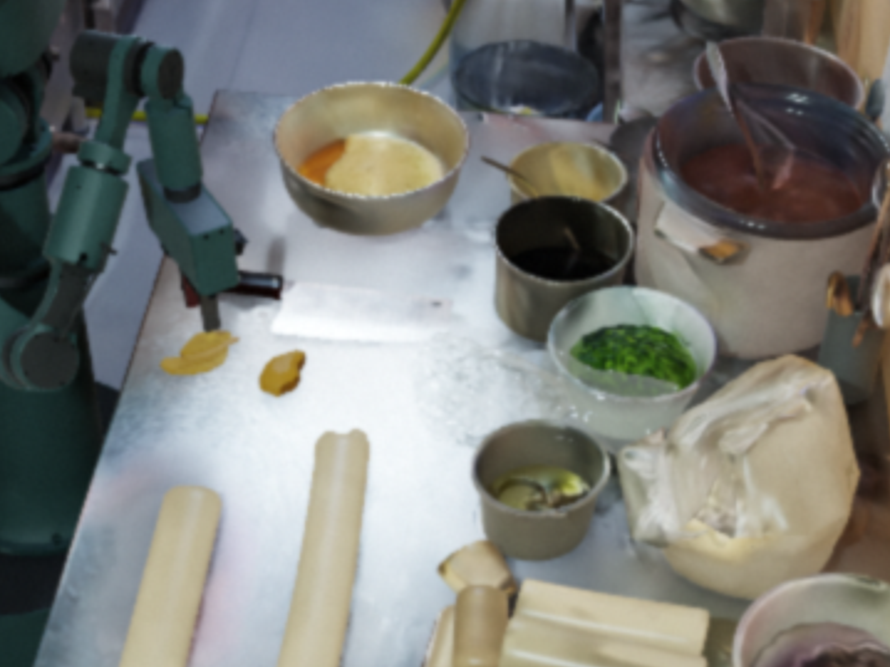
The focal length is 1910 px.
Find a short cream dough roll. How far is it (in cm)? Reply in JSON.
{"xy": [179, 556], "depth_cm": 175.1}
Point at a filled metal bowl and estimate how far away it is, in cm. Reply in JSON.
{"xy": [395, 182], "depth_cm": 215.7}
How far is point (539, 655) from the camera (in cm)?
155.2
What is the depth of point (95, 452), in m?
2.526
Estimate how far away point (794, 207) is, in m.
2.015
